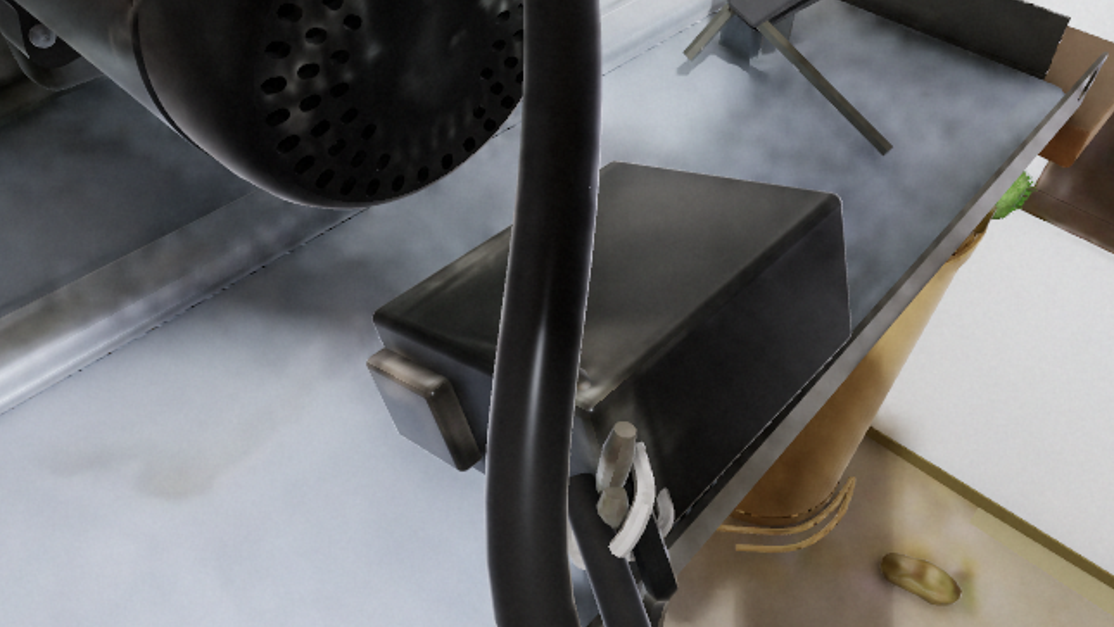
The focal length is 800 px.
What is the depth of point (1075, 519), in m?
1.185
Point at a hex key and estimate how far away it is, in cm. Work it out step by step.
Position in the image: (862, 125)
Edges: (760, 24), (888, 151)
Apparent size = √((888 − 760)² + (151 − 24)²) = 180 px
Real size ≈ 6.8 cm
Distance from the camera = focal length × real size ÷ apparent size = 800 × 6.8 ÷ 180 = 30.2 cm
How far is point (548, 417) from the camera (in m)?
0.068
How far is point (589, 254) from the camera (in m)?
0.071
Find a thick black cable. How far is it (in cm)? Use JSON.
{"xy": [565, 225], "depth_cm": 6.8}
